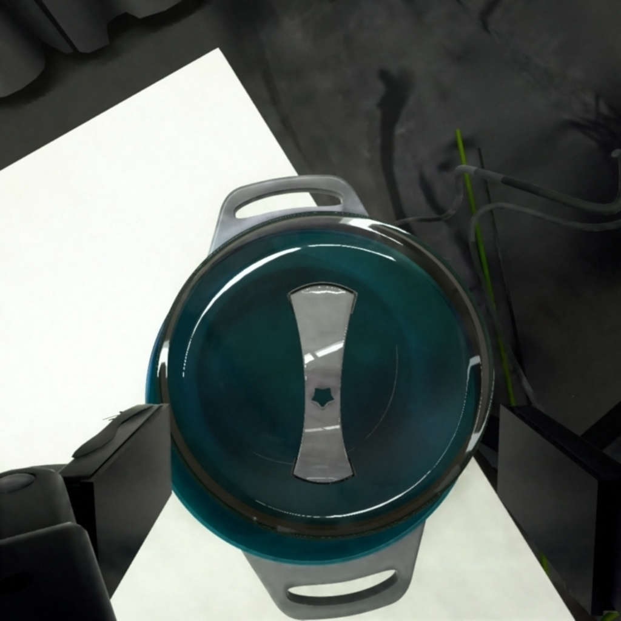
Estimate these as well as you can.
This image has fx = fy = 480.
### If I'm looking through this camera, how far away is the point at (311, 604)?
Around 16.1 cm.

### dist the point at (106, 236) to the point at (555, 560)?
They're about 22.7 cm apart.

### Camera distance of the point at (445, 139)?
Around 104.4 cm.

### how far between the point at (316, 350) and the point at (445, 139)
Somewhere around 101.9 cm.

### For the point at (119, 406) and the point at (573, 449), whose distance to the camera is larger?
Farther: the point at (119, 406)

